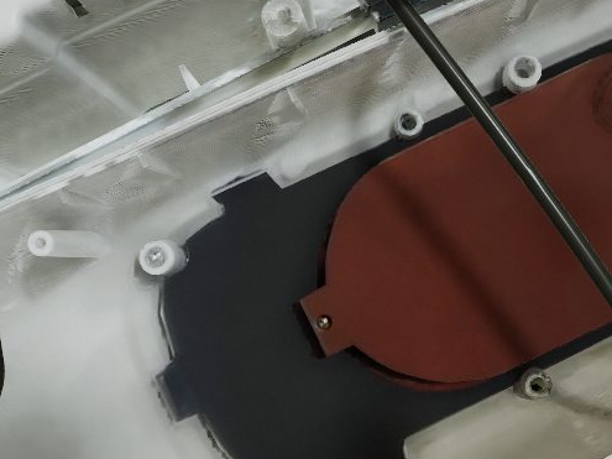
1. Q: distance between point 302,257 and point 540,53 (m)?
0.076 m.
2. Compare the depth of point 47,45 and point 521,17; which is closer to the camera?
Point 47,45.
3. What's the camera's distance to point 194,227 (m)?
0.264 m.
